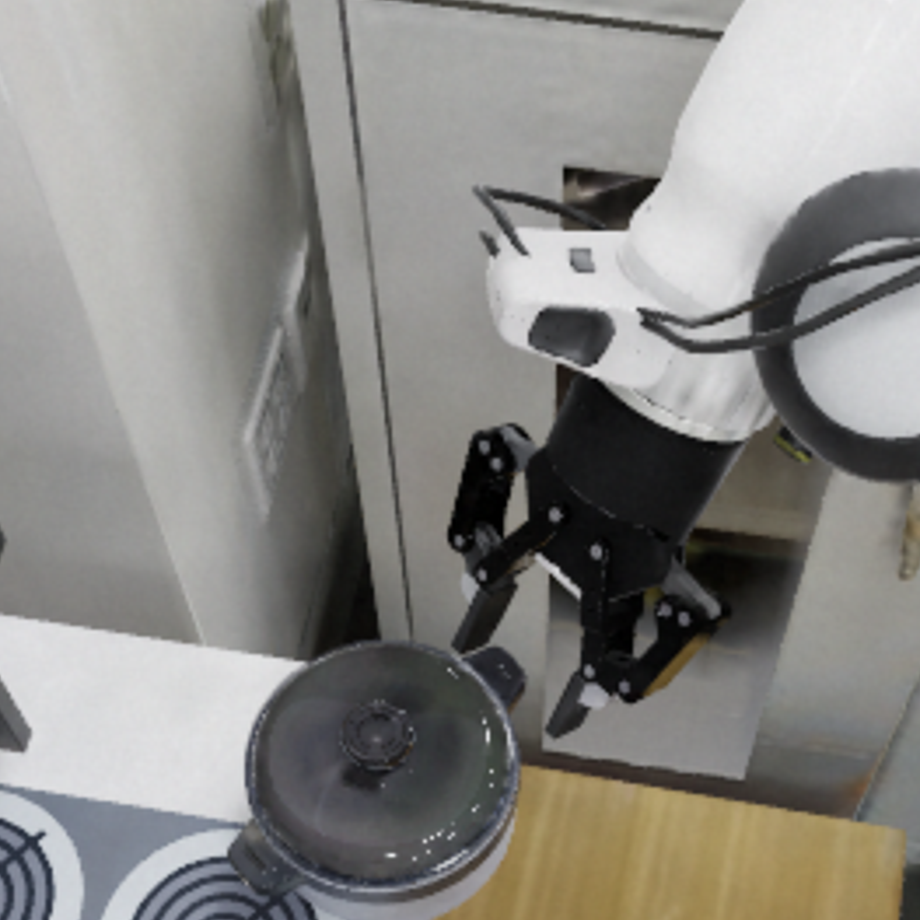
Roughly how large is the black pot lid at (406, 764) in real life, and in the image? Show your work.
Real size ≈ 12.1 cm
Endpoints: (245, 764), (517, 764)
Size in the image = 517 − 245 = 272 px
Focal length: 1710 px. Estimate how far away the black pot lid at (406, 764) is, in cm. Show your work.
Depth = focal length × real size / size in the image = 1710 × 12.1 / 272 = 76.1 cm
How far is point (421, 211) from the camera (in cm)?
99.9
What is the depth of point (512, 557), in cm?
75.9
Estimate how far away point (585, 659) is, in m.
0.754
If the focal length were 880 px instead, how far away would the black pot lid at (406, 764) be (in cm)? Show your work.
Depth = focal length × real size / size in the image = 880 × 12.1 / 272 = 39.1 cm
